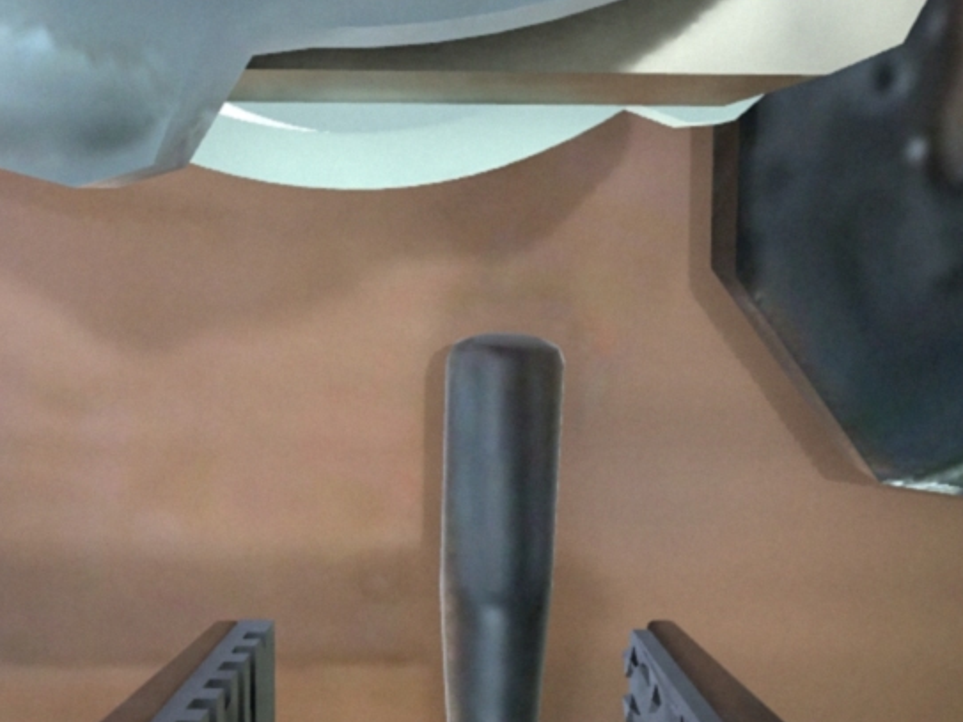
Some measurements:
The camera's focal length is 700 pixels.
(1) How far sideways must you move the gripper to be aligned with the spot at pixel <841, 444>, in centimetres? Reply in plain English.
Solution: About 6.6cm to the right.
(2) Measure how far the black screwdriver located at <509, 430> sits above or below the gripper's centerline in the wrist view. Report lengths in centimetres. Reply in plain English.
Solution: That's 3.3cm up, gripper frame.
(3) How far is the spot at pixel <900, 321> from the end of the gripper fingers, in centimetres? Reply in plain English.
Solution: Close to 8.5cm.
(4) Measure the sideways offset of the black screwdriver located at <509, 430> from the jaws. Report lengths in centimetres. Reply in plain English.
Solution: 0.9cm to the right, more or less.
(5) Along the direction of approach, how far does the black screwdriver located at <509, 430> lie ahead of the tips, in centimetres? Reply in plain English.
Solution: About 2.0cm.
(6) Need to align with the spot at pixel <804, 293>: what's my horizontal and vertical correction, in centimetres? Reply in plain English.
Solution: 5.2cm to the right and 5.2cm up.
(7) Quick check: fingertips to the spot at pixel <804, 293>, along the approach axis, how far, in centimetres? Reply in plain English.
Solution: About 2.1cm, forward only.
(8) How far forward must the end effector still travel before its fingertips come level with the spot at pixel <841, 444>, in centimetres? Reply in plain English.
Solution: Estimated 3.6cm.
